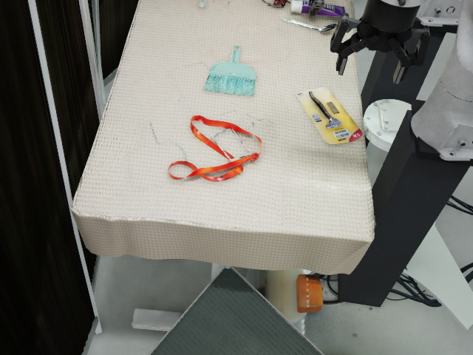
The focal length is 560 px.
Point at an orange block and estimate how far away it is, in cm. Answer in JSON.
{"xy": [307, 284], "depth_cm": 179.6}
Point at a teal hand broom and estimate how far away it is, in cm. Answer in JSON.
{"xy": [242, 82], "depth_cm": 135.5}
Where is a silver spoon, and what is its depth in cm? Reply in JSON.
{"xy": [324, 29], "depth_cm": 151.8}
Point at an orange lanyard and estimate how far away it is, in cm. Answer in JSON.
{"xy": [232, 143], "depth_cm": 122.3}
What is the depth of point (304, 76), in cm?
139.7
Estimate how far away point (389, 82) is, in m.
1.750
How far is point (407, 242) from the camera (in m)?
1.537
